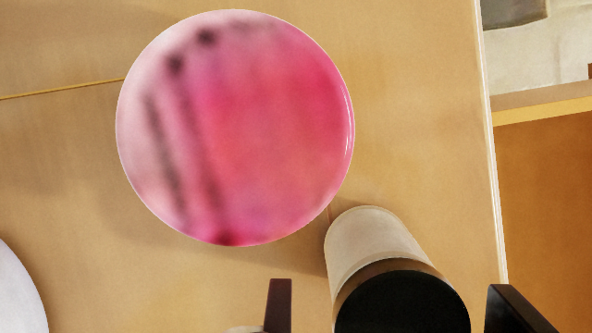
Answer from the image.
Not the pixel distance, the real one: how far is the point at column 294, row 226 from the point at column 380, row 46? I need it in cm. 14.7 centimetres
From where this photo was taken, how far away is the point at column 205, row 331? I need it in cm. 26.2 centimetres
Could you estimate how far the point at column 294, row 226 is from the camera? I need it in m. 0.114 metres
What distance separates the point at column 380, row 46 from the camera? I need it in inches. 9.3 inches
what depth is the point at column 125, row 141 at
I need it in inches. 4.3 inches
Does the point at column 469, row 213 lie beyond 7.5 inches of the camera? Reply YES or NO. YES
